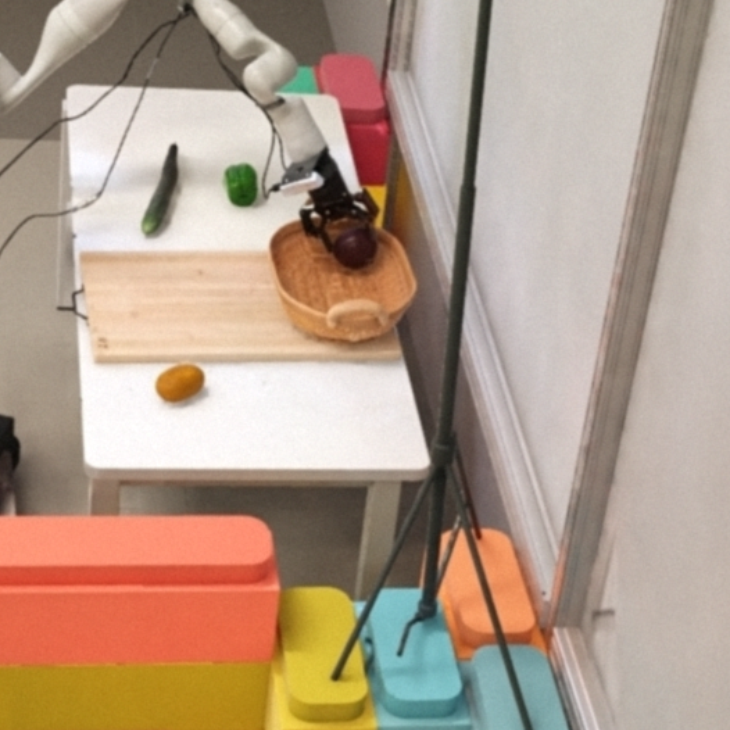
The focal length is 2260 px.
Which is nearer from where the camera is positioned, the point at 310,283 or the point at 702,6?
the point at 702,6

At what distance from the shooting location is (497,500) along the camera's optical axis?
4387 millimetres

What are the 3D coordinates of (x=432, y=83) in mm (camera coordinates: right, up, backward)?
(150, 624, -5025)

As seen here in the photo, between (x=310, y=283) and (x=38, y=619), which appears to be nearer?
(x=38, y=619)

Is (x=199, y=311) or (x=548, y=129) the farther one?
(x=199, y=311)

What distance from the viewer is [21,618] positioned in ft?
11.46

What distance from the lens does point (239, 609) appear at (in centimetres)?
354.3

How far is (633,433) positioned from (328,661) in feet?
2.01

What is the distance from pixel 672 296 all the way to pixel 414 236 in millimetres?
2089

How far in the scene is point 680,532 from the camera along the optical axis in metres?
3.18

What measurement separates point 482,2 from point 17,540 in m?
1.13

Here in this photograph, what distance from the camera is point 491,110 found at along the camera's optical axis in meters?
4.42

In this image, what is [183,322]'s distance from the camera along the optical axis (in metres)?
4.21

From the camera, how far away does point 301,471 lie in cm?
390.6

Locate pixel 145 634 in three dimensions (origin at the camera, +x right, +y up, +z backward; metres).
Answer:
(-0.345, -0.424, -3.546)

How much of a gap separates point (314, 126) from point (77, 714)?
125.3 centimetres

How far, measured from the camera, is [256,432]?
3.98m

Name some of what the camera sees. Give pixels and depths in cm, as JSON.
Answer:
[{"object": "red foam block", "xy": [31, 587], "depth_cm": 347.4}, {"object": "wooden cutting board", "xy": [129, 299], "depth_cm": 425.6}, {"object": "light stand", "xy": [443, 453], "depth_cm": 345.5}]
